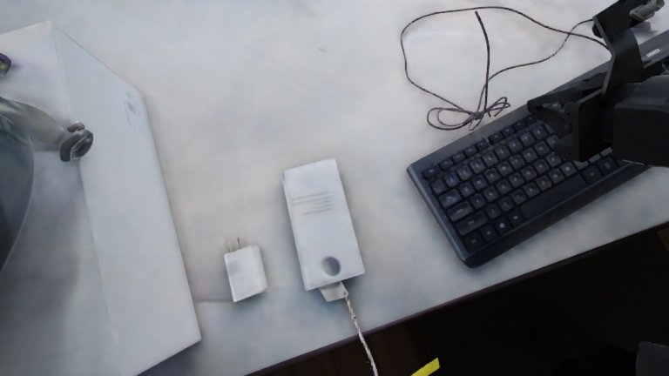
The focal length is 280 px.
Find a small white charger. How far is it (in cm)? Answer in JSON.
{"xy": [241, 275], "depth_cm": 32.5}
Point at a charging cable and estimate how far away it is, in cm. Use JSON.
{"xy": [335, 287], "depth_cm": 33.3}
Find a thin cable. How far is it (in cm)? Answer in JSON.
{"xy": [447, 109], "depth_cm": 37.6}
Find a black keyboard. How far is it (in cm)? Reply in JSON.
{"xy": [439, 213], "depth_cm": 34.8}
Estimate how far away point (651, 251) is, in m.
0.654
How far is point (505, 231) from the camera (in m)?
0.341
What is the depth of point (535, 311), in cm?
62.8
